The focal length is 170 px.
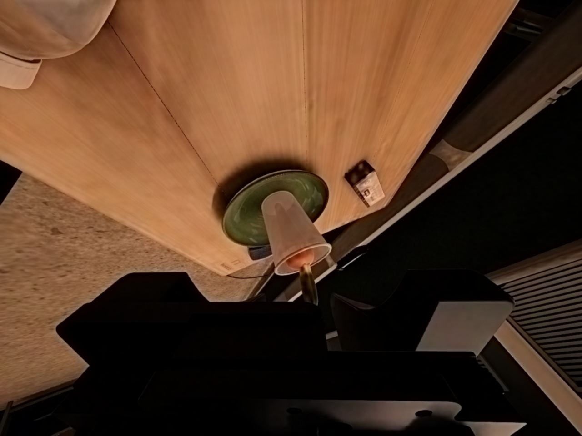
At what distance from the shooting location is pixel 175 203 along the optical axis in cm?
25.6

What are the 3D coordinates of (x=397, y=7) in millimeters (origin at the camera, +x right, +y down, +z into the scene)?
(108, -213, 175)

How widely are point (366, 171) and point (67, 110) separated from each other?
1.262 ft

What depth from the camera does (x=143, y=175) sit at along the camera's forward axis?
0.207 meters

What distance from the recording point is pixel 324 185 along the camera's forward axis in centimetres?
29.4

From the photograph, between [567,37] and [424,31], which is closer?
[424,31]

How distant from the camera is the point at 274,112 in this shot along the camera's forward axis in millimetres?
210

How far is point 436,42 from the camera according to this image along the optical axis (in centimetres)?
21.9

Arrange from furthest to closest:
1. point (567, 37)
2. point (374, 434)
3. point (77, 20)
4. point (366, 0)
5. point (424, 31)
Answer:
point (567, 37), point (424, 31), point (366, 0), point (77, 20), point (374, 434)

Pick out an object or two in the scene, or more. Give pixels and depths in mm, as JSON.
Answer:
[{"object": "translucent plastic cup", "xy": [280, 212], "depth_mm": 275}]

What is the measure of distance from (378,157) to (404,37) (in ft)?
0.615

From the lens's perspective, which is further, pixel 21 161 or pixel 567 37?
pixel 567 37

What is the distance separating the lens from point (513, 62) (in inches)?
19.04

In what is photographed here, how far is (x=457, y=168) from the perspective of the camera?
612mm

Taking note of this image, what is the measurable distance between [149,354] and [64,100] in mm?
220

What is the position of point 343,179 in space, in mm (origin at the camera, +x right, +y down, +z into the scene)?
(115, -83, 374)

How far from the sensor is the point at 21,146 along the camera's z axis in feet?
0.491

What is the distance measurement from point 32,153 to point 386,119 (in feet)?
1.395
